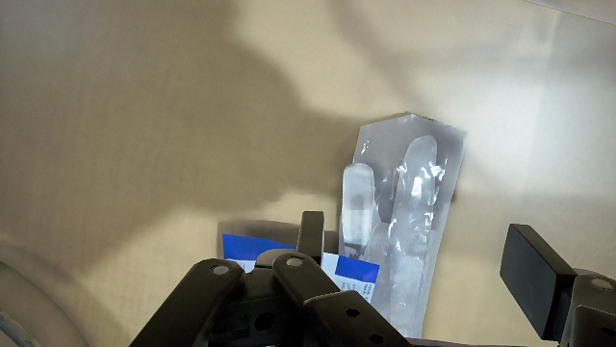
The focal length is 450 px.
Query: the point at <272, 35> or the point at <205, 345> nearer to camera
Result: The nearer to the camera, of the point at <272, 35> and the point at <205, 345>, is the point at <205, 345>.
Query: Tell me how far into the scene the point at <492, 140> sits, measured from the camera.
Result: The depth of the point at <492, 140> is 7.7 inches.
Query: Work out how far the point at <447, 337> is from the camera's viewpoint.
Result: The z-distance from the camera to the point at <447, 337> is 8.9 inches.
